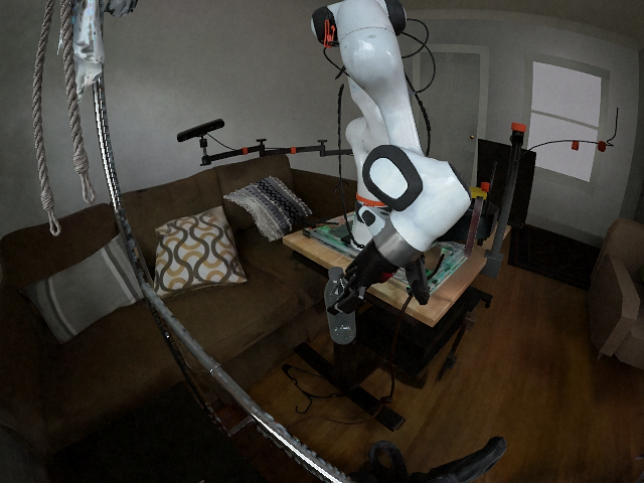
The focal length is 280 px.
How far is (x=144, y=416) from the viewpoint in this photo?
23.33 inches

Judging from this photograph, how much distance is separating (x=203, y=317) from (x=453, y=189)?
38.13 inches

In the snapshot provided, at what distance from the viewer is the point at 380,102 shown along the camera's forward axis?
1.590ft

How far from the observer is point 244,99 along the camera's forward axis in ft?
6.38

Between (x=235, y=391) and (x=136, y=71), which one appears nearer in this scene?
(x=235, y=391)

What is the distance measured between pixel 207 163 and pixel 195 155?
42.49 inches

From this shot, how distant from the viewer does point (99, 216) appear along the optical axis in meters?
1.08

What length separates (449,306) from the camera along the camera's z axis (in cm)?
66.2

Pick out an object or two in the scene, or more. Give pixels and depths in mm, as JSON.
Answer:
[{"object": "grey striped cushion", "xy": [84, 281], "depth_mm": 905}, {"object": "clothes rack", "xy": [319, 469], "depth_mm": 215}, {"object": "clear bottle", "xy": [343, 332], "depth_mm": 584}, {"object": "fringed pillow", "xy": [274, 204], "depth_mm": 1545}, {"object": "dark jacket", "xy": [465, 468], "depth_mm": 266}, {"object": "patterned cushion", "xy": [185, 252], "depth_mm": 1099}]

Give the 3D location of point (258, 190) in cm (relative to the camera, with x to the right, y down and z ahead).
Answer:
(-37.9, -30.2, 160.2)

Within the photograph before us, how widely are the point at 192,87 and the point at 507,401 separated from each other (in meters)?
2.68

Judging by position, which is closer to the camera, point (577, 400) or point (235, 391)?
point (235, 391)

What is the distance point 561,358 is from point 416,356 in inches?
40.51

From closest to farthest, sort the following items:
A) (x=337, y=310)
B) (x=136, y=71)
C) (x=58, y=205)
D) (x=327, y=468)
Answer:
(x=327, y=468)
(x=337, y=310)
(x=58, y=205)
(x=136, y=71)

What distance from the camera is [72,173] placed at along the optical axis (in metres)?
1.14

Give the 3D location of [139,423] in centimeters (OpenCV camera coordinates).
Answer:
(-53.6, 53.3, 56.7)

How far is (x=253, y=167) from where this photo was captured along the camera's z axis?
172.7cm

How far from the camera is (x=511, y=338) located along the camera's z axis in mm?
1365
